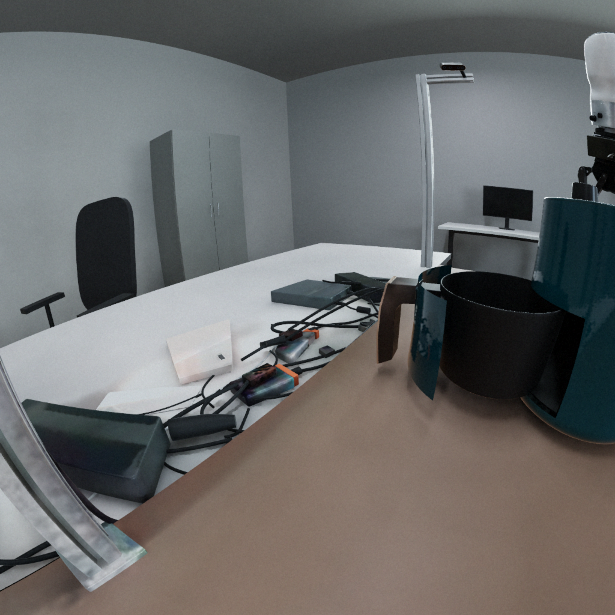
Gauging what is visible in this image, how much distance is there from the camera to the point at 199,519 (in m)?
0.21

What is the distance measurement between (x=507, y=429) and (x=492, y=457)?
0.180 ft

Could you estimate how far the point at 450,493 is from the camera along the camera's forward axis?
225 mm

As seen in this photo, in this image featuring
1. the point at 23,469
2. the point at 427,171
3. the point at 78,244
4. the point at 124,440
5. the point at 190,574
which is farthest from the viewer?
the point at 78,244

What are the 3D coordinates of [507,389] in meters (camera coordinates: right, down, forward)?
(0.223, 0.092, 0.285)

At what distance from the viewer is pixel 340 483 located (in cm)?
25.5

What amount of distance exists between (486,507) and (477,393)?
0.451 feet

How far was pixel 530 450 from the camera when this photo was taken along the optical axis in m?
0.25

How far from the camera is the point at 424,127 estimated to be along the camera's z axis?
93.7 cm

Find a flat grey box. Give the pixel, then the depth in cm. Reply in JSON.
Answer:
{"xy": [318, 297], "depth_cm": 72.5}

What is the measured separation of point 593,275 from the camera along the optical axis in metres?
0.20

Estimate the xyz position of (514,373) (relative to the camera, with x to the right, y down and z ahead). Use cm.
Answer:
(22.4, 7.1, 27.5)

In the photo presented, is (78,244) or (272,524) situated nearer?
(272,524)

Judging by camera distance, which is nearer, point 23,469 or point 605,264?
point 23,469

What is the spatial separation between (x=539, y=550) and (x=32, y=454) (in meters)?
0.37

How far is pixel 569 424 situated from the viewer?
230mm

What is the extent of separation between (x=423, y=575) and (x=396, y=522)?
0.182ft

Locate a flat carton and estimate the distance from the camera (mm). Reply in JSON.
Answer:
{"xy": [191, 359], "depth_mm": 493}

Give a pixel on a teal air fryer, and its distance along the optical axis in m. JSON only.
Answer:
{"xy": [501, 336], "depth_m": 0.268}

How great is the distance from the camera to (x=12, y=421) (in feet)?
0.34
